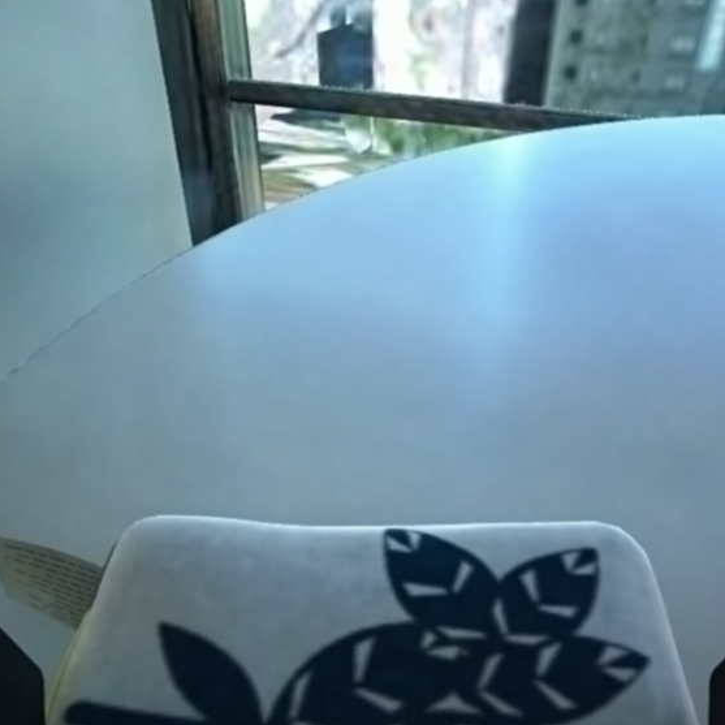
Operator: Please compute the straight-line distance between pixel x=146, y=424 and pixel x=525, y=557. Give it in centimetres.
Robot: Approximately 18.2 centimeters.
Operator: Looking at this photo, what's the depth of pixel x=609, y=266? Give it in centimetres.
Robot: Looks like 34.6 centimeters.
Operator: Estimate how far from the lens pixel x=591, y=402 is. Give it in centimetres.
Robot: Close to 26.1 centimeters.
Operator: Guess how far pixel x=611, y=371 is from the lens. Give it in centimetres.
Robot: It's 27.6 centimeters away.
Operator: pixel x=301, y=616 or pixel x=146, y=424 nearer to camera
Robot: Pixel x=301, y=616.
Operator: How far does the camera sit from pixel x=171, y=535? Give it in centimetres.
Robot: I'd say 10.3 centimeters.
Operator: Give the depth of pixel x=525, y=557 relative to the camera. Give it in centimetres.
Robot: I'd estimate 9.9 centimeters.
